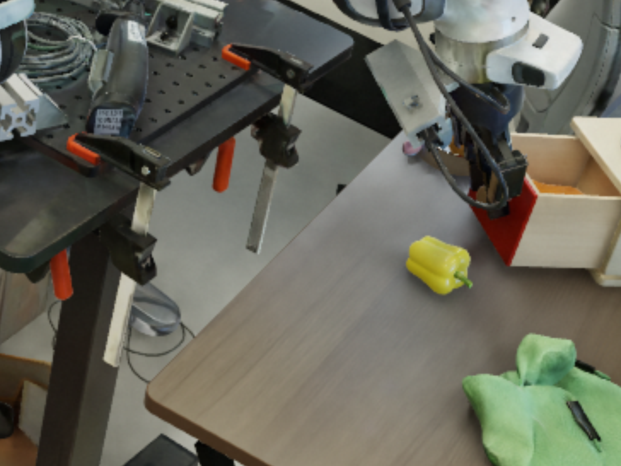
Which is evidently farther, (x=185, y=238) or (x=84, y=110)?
(x=185, y=238)

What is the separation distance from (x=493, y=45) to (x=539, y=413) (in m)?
0.332

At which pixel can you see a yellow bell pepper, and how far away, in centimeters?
[437,268], 139.2 centimeters

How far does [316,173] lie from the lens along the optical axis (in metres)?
2.813

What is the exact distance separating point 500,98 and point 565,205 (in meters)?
0.167

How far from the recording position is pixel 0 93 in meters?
1.294

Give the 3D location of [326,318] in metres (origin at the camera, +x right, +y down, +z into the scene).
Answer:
(0.015, 0.081, 1.344)

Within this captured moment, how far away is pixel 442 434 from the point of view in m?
1.253

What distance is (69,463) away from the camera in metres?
1.693

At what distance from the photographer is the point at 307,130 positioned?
115.44 inches

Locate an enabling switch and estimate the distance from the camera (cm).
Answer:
[123,103], 131.3 cm

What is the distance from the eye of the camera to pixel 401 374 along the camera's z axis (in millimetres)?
1305

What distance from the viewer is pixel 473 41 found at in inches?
50.87

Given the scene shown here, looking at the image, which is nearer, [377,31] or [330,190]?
[330,190]

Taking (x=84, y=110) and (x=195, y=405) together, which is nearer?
(x=195, y=405)

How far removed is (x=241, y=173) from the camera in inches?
108.42

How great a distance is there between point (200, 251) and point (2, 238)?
52.04 inches

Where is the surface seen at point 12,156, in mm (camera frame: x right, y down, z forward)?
(-279, -72, 1309)

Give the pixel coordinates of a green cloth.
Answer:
(534,412)

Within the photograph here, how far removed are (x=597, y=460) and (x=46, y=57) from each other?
658 millimetres
